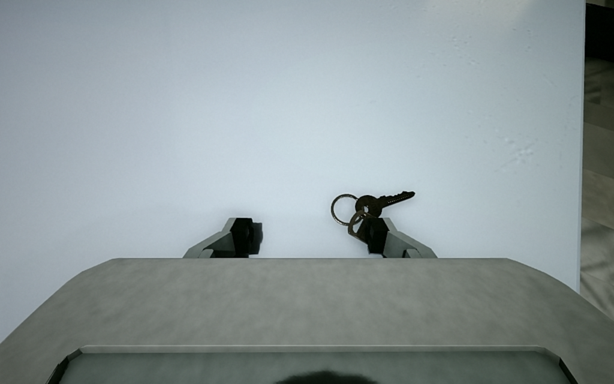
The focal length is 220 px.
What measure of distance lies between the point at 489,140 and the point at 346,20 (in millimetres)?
210

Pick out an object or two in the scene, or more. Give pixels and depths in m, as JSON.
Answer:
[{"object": "keys", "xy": [385, 201], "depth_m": 0.162}]

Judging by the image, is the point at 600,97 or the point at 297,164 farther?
the point at 600,97

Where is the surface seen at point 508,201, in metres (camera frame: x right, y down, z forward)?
(0.152, 0.007, 0.162)

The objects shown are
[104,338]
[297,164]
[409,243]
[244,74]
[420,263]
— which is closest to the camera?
[104,338]

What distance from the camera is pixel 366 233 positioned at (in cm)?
14.6

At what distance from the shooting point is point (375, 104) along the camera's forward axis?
205 mm

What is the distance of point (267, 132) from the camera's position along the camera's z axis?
0.642 ft

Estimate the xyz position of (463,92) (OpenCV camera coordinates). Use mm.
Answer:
(151, -96, 207)

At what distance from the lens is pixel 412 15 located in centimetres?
25.9

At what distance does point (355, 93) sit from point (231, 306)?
0.206 metres

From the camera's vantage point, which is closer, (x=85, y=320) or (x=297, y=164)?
(x=85, y=320)

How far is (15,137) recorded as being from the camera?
0.198 metres

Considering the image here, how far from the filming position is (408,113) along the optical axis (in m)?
0.199

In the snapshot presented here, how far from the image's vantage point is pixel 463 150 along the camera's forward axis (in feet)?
0.596

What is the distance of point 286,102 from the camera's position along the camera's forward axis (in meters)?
0.210

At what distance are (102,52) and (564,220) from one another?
467 millimetres

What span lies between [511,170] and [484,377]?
175 mm
